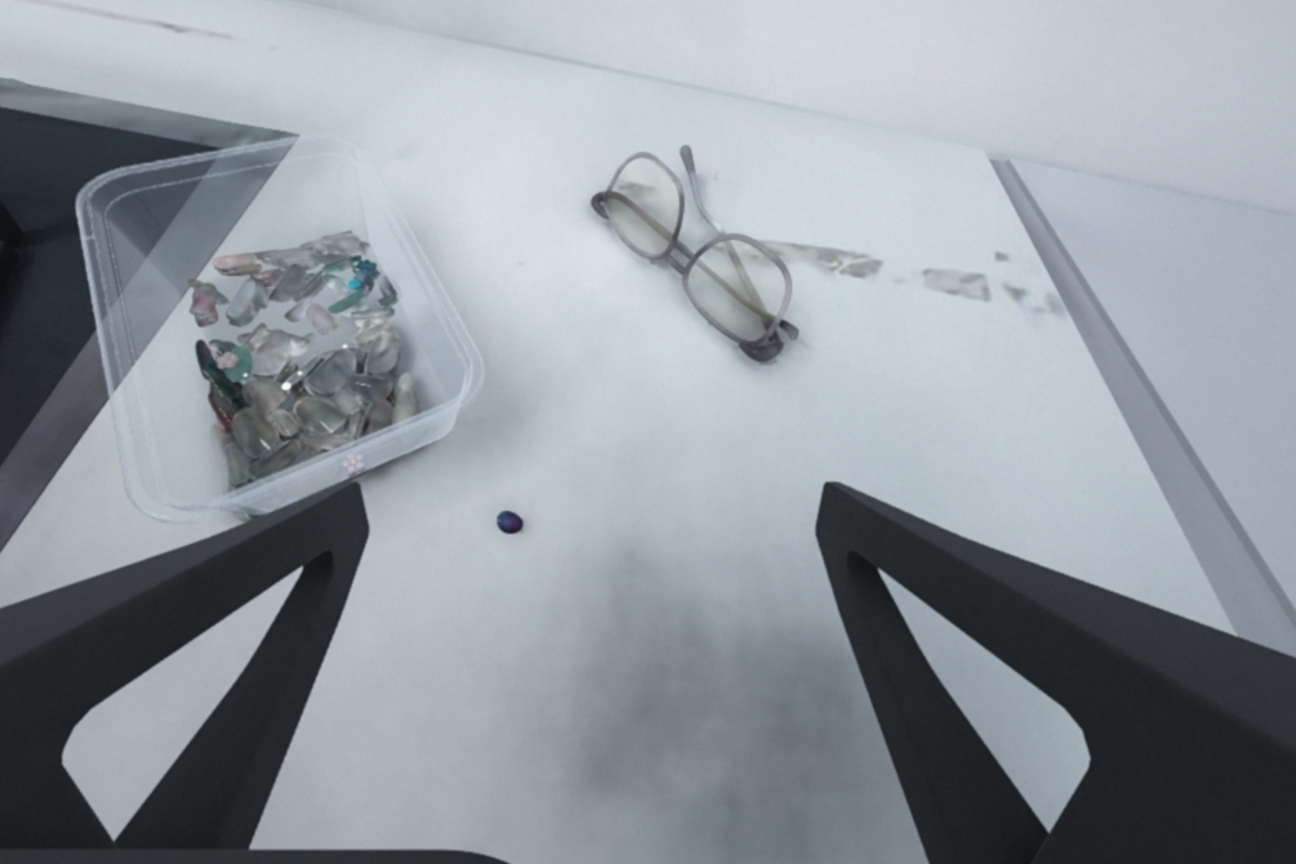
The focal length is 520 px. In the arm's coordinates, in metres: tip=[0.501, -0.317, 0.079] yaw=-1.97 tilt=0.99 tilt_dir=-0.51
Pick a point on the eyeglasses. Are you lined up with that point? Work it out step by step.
Eyeglasses: at (728, 264)
Where the gripper would land, going straight down: (553, 591)
Gap right in the image: about 0.081 m
Gap up in the image: about 0.155 m
Image right, in the arm's axes = (cos(yaw), sin(yaw)) = (cos(-1.97), sin(-1.97)) = (-0.389, -0.921)
Image up, in the arm's axes = (-sin(yaw), cos(yaw)) = (0.921, -0.389)
Move = gap right * image right + gap up * image up = 0.081 * (-0.389, -0.921) + 0.155 * (0.921, -0.389) = (0.111, -0.135) m
Goal = tip + move = (0.501, -0.317) + (0.111, -0.135) = (0.612, -0.452) m
Length of the move = sqrt(0.111^2 + (-0.135)^2) = 0.175 m
Lined up (within 0.02 m)? 0.175 >= 0.02, so no
